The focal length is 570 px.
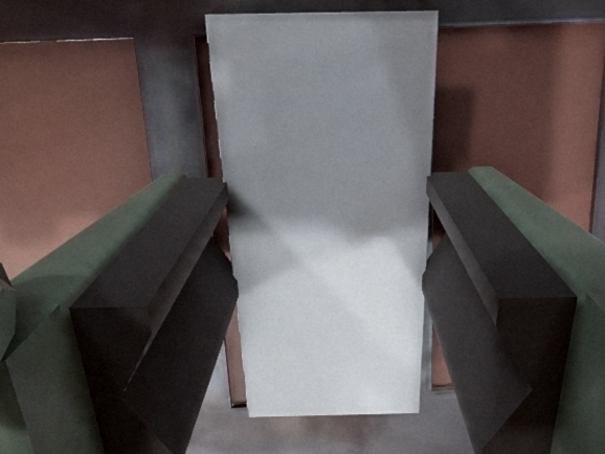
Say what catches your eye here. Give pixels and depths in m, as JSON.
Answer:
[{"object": "white strip", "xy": [357, 239], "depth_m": 0.102}]

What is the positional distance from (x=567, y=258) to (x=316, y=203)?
4.8 cm

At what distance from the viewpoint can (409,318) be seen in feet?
0.349

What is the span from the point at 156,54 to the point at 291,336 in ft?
0.190

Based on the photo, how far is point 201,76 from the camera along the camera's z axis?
115 millimetres

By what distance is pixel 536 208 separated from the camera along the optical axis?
0.248ft

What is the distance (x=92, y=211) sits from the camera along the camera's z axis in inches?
4.66

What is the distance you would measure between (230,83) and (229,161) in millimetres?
12

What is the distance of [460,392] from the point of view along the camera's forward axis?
7.1 centimetres

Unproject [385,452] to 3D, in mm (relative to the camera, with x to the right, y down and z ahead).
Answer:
(19, 53, 128)

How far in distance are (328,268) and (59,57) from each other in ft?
0.208

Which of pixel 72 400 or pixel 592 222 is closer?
pixel 72 400

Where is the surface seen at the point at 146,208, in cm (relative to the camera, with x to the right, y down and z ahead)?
(-2.2, -0.2, 8.3)

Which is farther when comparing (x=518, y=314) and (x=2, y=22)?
(x=2, y=22)

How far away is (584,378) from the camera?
51mm

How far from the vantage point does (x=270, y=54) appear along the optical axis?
0.302 feet

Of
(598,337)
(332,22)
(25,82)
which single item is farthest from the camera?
(25,82)

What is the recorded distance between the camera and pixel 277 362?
11.0cm
